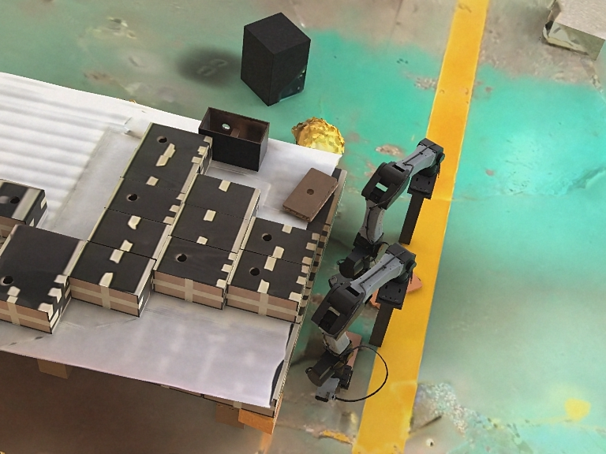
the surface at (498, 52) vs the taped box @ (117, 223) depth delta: 132 cm
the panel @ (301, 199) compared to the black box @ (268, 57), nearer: the panel
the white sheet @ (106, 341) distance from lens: 254 cm
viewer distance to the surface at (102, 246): 262 cm
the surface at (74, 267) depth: 256 cm
